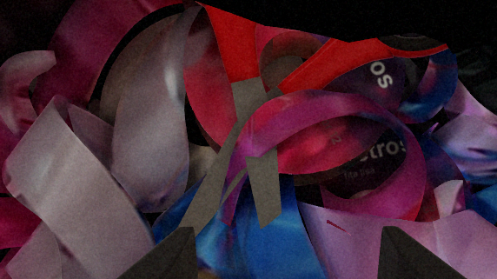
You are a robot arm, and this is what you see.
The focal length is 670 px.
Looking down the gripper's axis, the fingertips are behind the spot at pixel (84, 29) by 208 mm.
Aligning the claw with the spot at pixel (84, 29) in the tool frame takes 96 mm to the left and 28 mm down.
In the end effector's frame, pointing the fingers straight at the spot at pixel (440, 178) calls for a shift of 81 mm to the right and 99 mm down.
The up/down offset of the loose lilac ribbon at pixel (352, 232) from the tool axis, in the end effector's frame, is 104 mm down.
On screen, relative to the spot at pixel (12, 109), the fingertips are lower.
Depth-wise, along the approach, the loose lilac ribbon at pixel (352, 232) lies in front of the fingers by 147 mm.
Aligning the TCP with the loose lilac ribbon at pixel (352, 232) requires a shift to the right.
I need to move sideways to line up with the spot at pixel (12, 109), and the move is 129 mm to the left.
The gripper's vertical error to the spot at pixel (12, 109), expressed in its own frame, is 60 mm down.
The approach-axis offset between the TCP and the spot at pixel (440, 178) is 186 mm.
